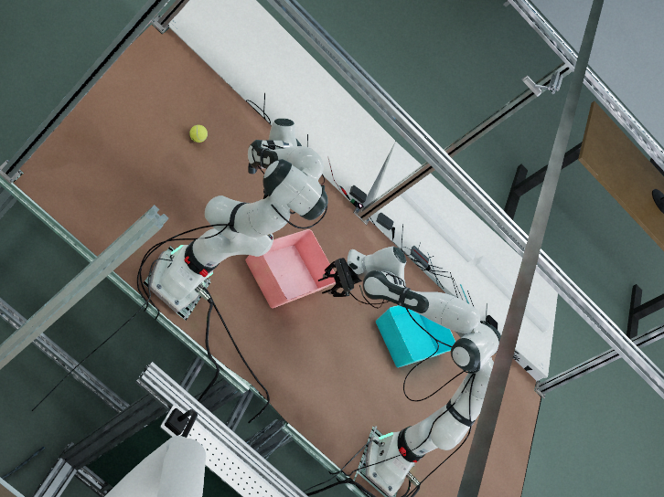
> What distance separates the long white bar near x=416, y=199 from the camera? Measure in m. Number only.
4.7
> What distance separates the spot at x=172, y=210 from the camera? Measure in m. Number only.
3.6
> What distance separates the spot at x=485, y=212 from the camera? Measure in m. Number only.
2.8
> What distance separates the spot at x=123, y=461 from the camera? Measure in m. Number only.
3.5
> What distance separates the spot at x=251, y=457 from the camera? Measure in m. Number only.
3.3
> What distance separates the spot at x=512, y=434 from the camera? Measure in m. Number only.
4.4
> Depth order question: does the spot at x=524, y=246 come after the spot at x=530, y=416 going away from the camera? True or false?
false
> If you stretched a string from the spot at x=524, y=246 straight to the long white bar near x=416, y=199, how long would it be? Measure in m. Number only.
1.9
